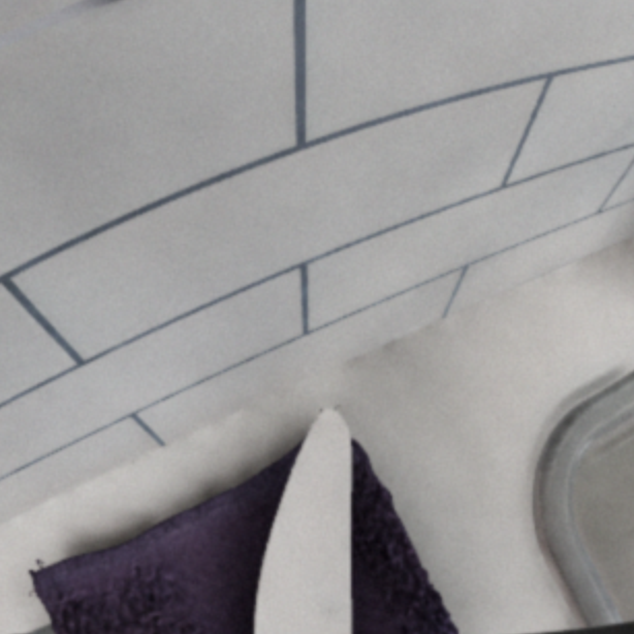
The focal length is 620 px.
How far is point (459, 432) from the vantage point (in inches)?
7.41

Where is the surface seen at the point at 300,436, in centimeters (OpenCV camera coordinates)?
(-0.5, 3.7, 18.7)

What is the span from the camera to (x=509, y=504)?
178 mm

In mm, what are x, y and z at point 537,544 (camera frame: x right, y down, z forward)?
(68, 69, 173)

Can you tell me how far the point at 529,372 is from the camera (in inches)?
7.76

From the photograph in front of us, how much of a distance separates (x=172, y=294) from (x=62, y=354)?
2.4cm

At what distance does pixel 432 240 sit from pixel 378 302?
0.087ft

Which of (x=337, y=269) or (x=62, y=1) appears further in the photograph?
(x=337, y=269)

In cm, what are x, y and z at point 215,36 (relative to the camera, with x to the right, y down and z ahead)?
(-1.2, -3.4, 6.9)

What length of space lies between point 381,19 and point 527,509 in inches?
6.00

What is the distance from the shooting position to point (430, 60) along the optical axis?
8.9 centimetres

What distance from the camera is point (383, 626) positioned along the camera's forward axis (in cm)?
14.5

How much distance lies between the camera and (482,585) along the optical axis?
0.550 ft

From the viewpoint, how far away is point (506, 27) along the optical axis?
0.289 feet

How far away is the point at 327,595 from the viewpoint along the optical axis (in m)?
0.138

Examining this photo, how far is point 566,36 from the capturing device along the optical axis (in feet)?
0.312

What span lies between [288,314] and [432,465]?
72 millimetres

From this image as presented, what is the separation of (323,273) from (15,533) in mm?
129

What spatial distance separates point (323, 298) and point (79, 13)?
9.9cm
